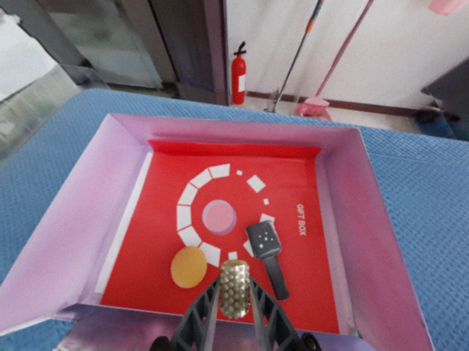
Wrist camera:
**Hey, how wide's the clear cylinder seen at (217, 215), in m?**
0.04

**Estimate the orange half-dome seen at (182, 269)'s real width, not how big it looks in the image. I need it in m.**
0.04

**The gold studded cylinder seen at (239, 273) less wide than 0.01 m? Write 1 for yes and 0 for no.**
0

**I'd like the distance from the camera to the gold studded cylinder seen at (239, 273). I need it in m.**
0.11

